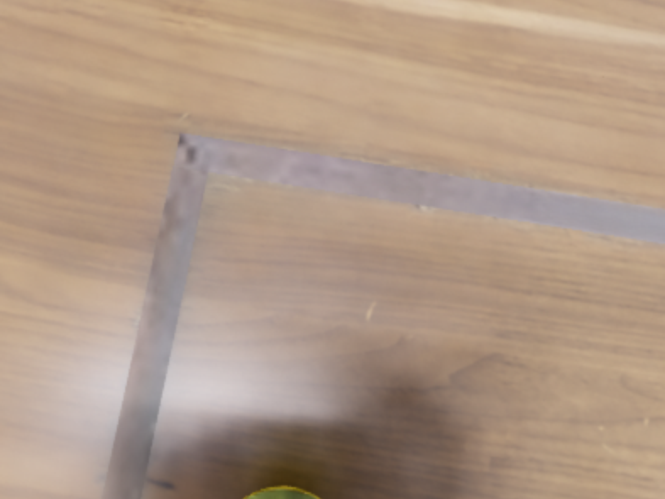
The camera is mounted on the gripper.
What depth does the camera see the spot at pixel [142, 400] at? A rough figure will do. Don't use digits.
seventeen centimetres

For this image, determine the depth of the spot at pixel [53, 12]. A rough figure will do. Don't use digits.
twenty centimetres

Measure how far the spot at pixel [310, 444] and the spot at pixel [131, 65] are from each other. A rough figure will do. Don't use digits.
twenty-one centimetres

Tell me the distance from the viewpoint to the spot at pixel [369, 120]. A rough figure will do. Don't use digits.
twenty-one centimetres

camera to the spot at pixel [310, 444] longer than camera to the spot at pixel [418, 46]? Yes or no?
no

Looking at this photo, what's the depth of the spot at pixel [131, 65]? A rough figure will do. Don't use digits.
twenty centimetres

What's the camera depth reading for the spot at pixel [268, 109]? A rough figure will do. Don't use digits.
twenty centimetres

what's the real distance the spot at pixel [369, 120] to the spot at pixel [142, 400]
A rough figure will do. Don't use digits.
eighteen centimetres

